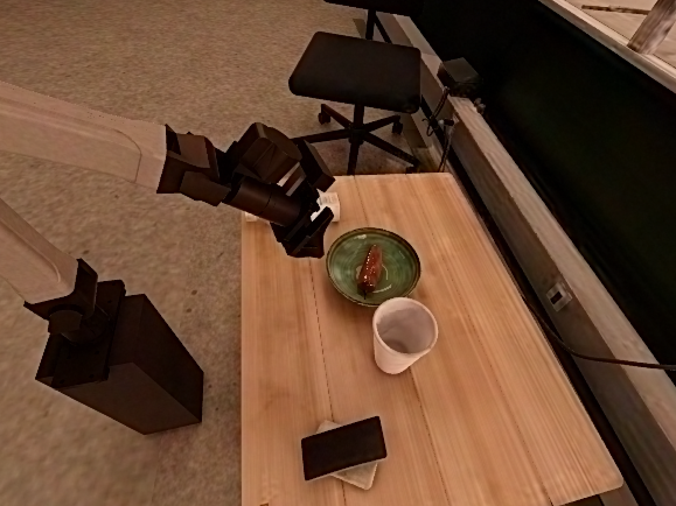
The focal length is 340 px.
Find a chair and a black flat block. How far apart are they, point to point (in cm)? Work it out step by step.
Chair: at (391, 67), depth ~ 136.1 cm
Black flat block: at (315, 454), depth ~ 47.9 cm
Offset across the image ~ 106.4 cm
Depth offset = 136.1 - 47.9 = 88.2 cm
Distance = sqrt(offset across the image**2 + depth offset**2) = sqrt(106.4**2 + 88.2**2) = 138.2 cm
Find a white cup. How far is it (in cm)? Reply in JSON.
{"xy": [399, 337], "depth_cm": 63.2}
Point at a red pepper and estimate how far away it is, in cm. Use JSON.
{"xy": [375, 260], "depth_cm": 71.4}
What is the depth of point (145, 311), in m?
0.649
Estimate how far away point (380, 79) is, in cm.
127.7
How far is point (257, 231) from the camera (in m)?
0.783
